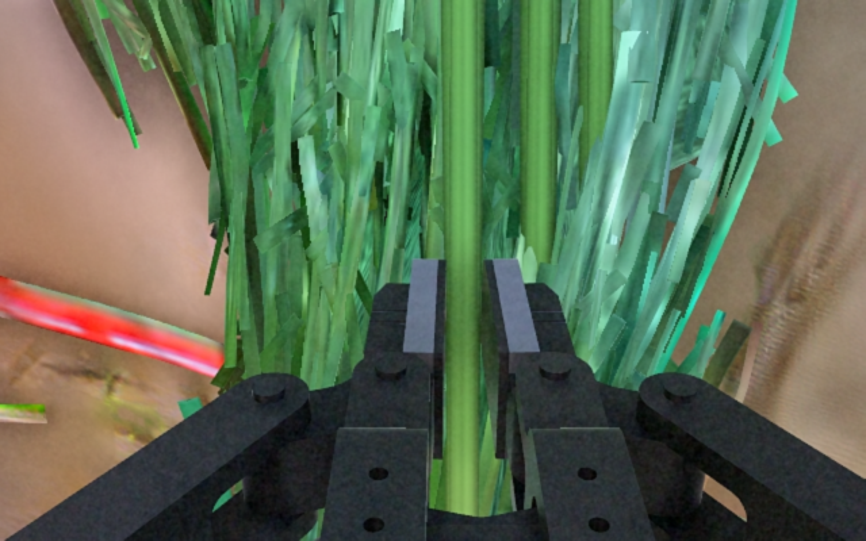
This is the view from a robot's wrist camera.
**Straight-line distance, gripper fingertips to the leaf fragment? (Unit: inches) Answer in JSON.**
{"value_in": 6.0}

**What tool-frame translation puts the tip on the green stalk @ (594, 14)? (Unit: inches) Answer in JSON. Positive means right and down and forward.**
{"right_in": 1.1, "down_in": -1.9, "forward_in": 1.8}

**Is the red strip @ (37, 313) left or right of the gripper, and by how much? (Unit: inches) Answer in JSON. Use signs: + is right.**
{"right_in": -4.6}

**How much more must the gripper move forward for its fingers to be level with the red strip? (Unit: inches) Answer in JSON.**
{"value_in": 2.5}

